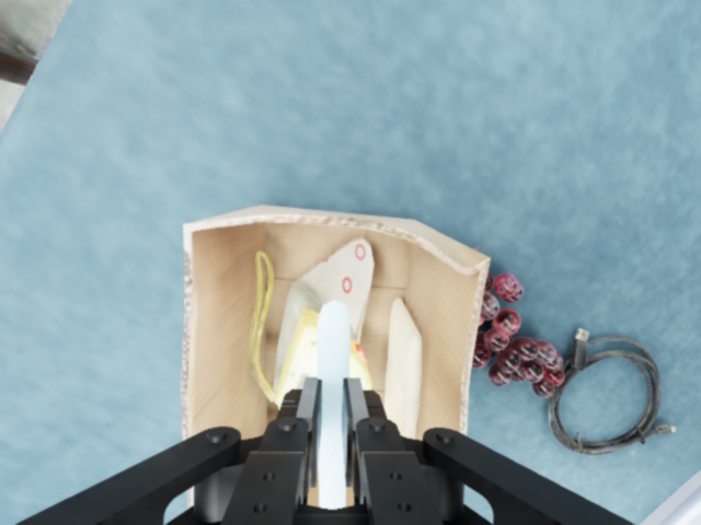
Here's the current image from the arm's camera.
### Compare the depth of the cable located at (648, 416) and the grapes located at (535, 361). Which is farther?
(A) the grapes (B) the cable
(B) the cable

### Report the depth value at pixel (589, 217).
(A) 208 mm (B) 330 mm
(B) 330 mm

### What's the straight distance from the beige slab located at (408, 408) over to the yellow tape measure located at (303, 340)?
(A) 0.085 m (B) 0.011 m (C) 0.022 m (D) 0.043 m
(A) 0.085 m

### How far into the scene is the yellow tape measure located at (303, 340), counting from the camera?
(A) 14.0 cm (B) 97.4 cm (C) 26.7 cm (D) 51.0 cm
(C) 26.7 cm

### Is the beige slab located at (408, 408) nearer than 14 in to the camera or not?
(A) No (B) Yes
(B) Yes

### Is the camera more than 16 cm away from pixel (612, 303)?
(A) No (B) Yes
(B) Yes

